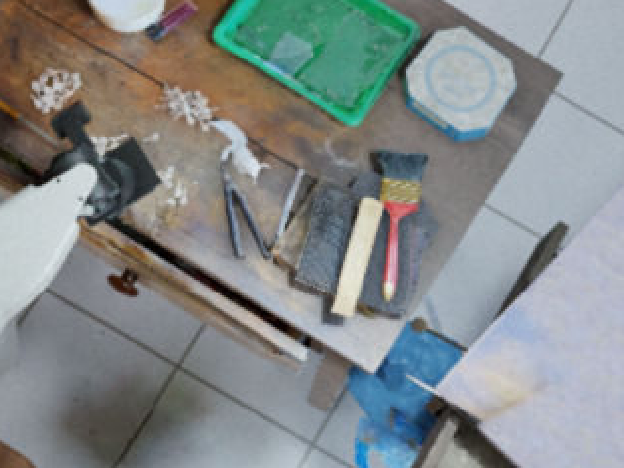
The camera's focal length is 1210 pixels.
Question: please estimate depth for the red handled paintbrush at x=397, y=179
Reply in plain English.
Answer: Close to 1.60m.

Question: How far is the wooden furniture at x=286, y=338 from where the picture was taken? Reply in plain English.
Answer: The wooden furniture at x=286, y=338 sits about 1.63m away.

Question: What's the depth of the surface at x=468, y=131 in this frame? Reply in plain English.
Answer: About 1.63m from the camera.

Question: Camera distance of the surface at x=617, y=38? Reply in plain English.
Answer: The surface at x=617, y=38 sits about 2.60m away.

